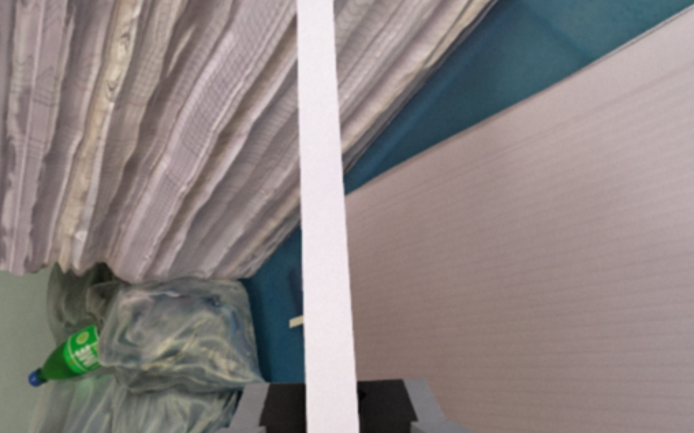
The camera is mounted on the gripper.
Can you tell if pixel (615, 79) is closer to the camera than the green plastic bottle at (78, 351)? Yes
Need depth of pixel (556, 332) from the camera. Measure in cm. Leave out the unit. 25.0
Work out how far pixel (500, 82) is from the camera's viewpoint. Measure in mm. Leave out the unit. 355
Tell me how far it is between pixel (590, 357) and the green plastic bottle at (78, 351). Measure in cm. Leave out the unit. 81.5
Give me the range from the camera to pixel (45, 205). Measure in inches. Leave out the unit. 17.2
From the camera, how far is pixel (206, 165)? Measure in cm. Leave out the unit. 43.1
